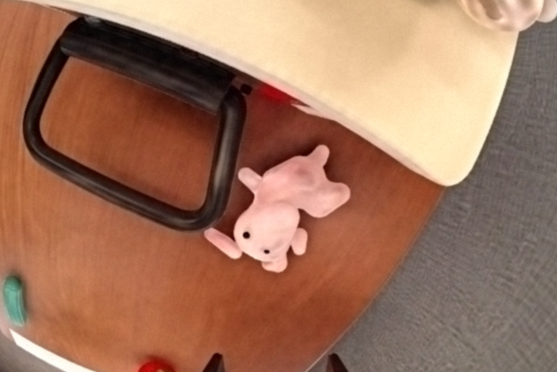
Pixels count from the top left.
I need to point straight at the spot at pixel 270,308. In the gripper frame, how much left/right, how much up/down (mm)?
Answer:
Left 4 mm, down 33 mm
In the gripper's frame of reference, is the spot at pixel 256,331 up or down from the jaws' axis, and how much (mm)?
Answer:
Down 61 mm
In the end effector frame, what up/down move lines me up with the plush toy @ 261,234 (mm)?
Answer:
Up 38 mm
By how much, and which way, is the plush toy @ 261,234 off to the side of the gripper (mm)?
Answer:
Left 7 mm
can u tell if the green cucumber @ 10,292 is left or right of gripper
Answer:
Left
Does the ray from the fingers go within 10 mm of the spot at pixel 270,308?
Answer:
No
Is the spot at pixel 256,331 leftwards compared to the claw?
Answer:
Yes
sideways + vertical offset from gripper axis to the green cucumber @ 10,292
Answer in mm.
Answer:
Left 234 mm, down 32 mm
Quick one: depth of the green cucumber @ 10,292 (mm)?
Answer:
120 mm
